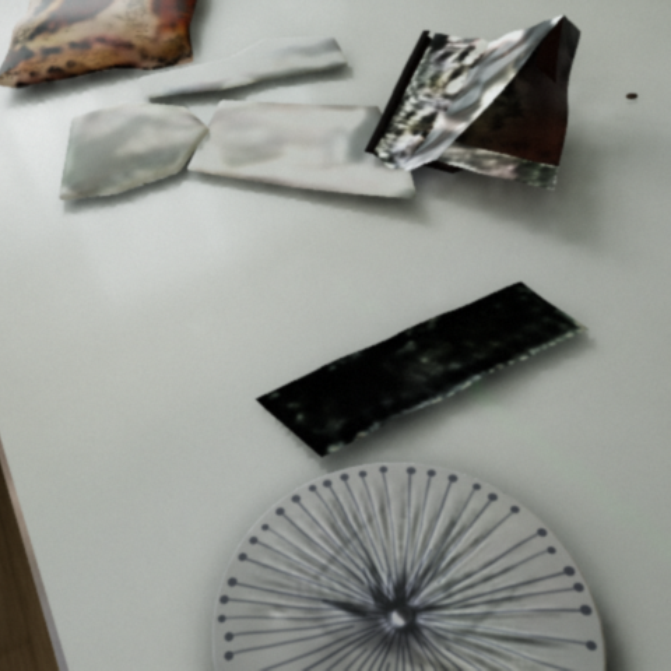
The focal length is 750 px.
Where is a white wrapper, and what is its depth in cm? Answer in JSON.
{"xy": [108, 165], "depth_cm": 41.2}
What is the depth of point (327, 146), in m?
0.39
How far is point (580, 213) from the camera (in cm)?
31.8
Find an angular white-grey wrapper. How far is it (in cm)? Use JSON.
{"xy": [283, 65], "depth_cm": 46.4}
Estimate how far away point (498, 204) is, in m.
0.33
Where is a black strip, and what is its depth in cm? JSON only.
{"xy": [366, 390], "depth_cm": 26.8}
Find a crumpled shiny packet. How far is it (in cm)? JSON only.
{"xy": [456, 123], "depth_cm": 35.5}
